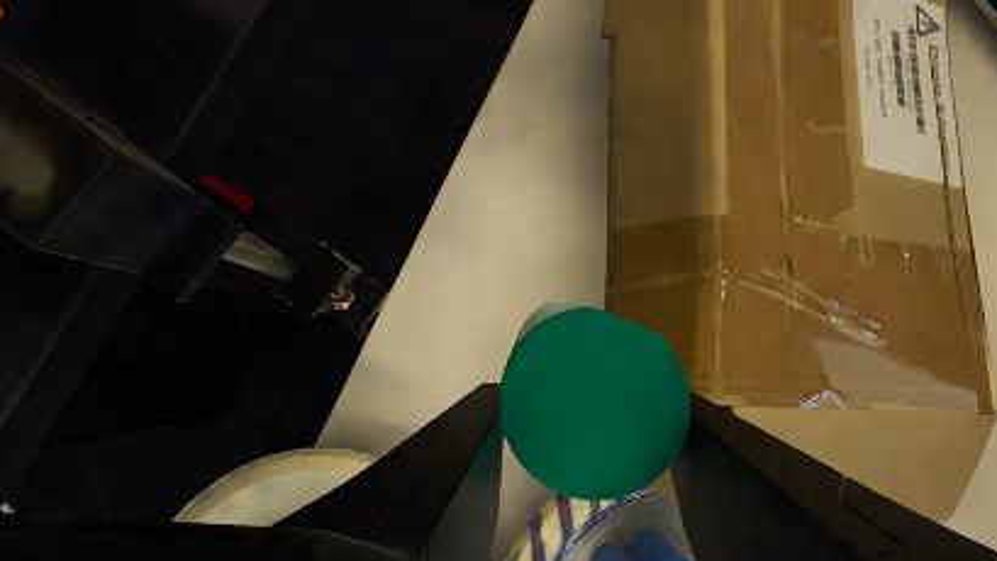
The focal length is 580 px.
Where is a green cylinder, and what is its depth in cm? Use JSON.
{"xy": [578, 367], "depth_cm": 9.0}
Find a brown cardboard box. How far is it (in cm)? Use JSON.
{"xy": [861, 320], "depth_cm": 18.5}
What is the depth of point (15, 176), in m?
0.079
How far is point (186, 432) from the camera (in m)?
0.978
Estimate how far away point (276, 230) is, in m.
0.167
